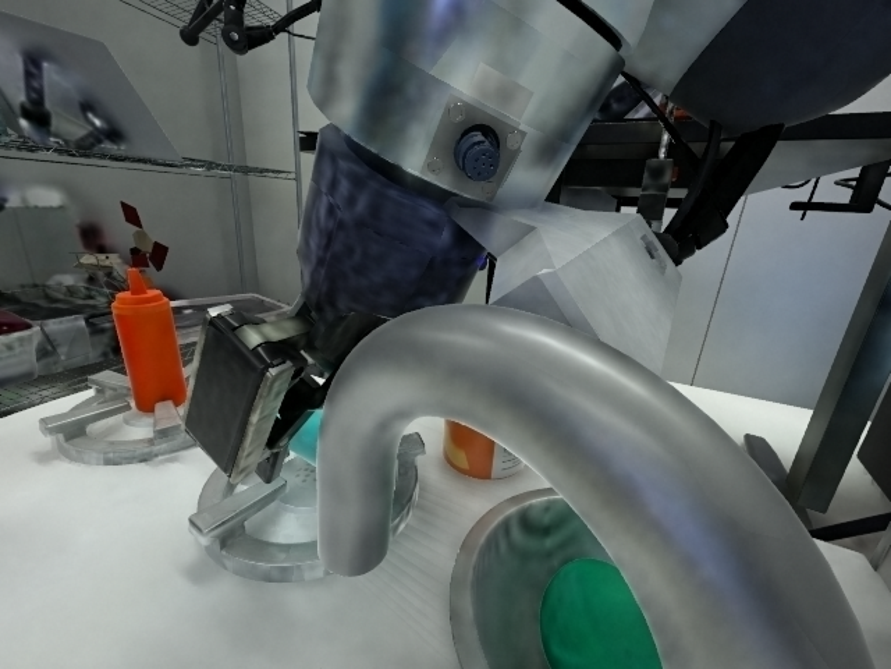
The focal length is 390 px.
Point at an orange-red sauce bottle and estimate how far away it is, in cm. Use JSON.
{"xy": [145, 361], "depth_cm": 29.0}
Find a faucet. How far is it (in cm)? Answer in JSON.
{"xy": [752, 579], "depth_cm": 3.5}
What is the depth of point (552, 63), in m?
0.090
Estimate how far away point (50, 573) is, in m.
0.188
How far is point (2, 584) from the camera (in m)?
0.181
